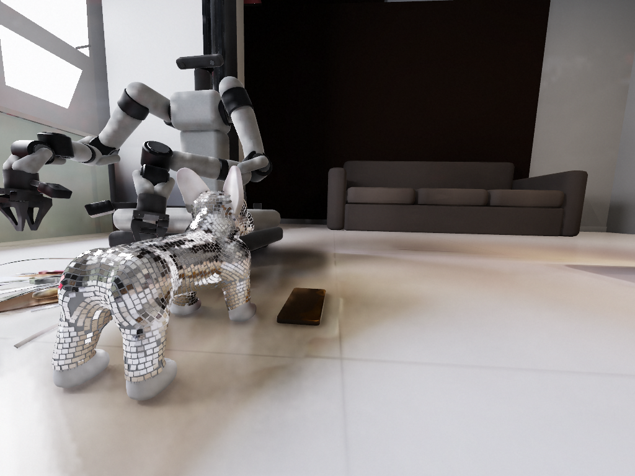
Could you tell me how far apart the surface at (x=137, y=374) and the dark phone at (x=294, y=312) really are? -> 23.2 centimetres
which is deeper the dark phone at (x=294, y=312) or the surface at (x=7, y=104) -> the surface at (x=7, y=104)
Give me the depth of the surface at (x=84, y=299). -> 23.0 centimetres
